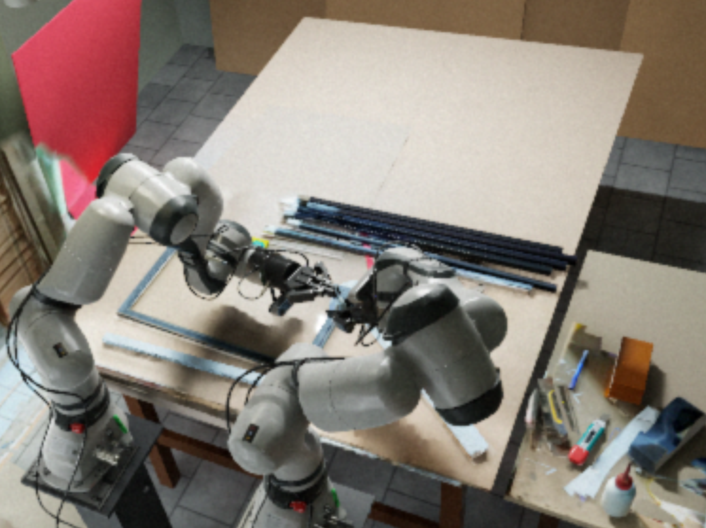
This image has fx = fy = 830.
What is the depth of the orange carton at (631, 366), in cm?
187.1
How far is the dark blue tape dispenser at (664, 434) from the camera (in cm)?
170.2
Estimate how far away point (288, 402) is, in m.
1.367
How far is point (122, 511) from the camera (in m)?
1.880
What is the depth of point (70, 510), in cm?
266.3
